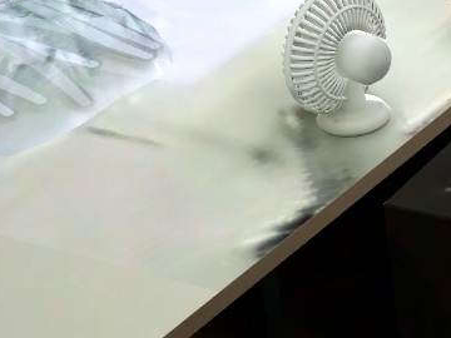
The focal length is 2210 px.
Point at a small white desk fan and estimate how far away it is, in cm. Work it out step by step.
Position in the image: (333, 63)
Edge pixels: (281, 59), (391, 59)
Span in pixels = 391 - 281 = 110 px
Real span ≈ 17.3 cm
Distance = focal length × real span / span in pixels = 2210 × 17.3 / 110 = 347.6 cm
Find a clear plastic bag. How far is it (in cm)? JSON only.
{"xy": [84, 38], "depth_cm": 384.6}
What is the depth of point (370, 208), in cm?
436.1
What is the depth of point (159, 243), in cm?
327.7
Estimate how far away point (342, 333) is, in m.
3.97
